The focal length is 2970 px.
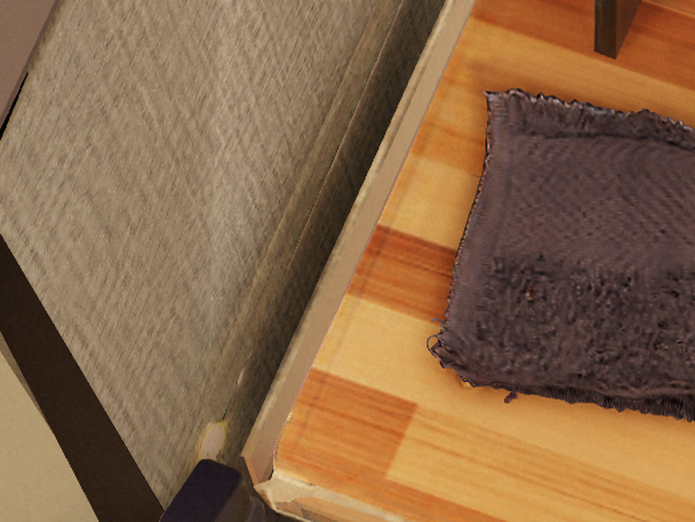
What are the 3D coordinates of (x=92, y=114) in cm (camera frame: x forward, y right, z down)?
(88.5, -7.5, -4.3)

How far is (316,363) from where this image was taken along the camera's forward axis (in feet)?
3.47

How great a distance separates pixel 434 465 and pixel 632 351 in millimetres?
80

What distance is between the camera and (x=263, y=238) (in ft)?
3.50

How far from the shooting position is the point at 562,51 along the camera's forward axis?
1100 mm

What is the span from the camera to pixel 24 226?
86.0cm

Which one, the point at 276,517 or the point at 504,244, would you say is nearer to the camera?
the point at 504,244

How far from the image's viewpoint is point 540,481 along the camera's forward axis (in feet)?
3.39

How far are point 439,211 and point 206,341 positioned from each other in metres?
0.10

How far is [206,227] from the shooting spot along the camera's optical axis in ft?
3.31

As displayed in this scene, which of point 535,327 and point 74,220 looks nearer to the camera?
point 74,220

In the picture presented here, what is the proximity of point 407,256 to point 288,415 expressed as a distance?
73 mm

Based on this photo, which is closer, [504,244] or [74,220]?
[74,220]

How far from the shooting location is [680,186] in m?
1.06

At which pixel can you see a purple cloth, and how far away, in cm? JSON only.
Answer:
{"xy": [612, 297], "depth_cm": 104.9}

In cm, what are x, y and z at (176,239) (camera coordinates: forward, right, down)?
(98.3, -5.6, -0.7)

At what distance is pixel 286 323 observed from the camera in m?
1.12

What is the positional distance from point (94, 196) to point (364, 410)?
7.16 inches
